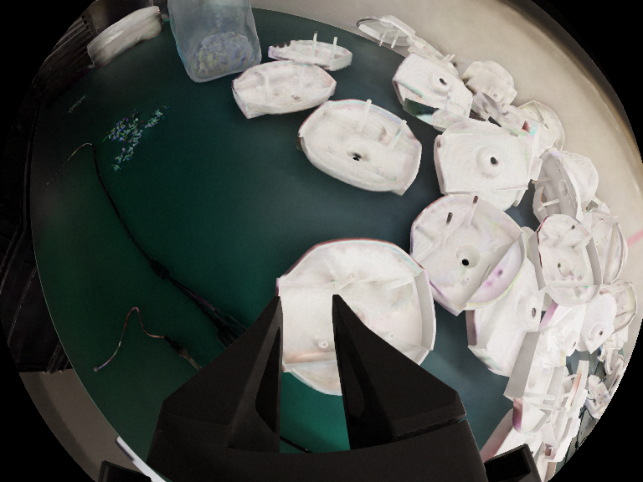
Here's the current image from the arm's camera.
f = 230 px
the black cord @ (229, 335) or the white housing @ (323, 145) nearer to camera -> Closer: the black cord
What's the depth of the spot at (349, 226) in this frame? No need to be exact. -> Around 19 centimetres.
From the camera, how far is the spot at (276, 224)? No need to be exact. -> It's roughly 19 centimetres from the lens.
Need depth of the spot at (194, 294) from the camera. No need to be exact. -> Roughly 15 centimetres.
